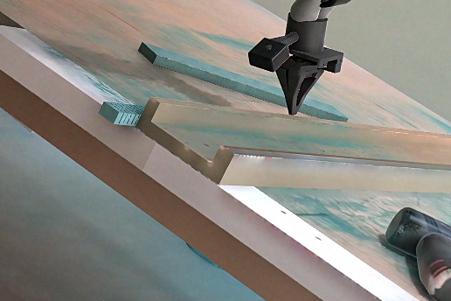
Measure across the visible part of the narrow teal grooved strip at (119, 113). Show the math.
Real size ~ 5.3 cm
Opposite edges: (98, 111), (140, 116)
Apparent size = sqrt((140 - 98)**2 + (116 - 111)**2) = 42 px
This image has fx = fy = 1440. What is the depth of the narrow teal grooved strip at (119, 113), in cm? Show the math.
Depth = focal length * real size / apparent size = 1440 * 5.3 / 42 = 181.7 cm
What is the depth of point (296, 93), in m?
2.037
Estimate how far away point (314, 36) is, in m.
2.009
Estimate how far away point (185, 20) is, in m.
2.573
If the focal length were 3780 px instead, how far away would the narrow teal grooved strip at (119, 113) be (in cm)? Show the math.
Depth = focal length * real size / apparent size = 3780 * 5.3 / 42 = 477.0 cm
